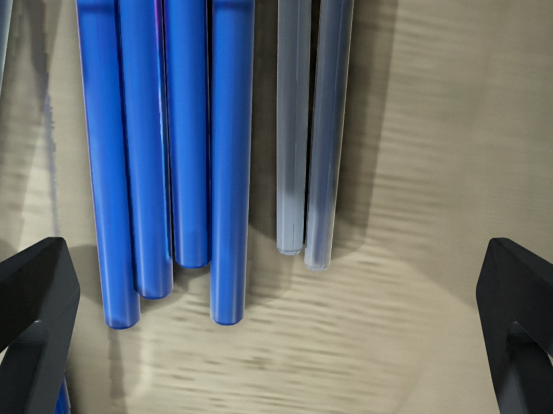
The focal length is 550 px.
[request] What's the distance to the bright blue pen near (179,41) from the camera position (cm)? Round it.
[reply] 15 cm
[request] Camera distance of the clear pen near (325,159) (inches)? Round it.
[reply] 6 in
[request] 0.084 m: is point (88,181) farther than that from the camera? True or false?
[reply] true
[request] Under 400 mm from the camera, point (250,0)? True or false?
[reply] true
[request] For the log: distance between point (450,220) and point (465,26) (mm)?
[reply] 58 mm
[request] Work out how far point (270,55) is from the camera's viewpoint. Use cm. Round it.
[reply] 16 cm
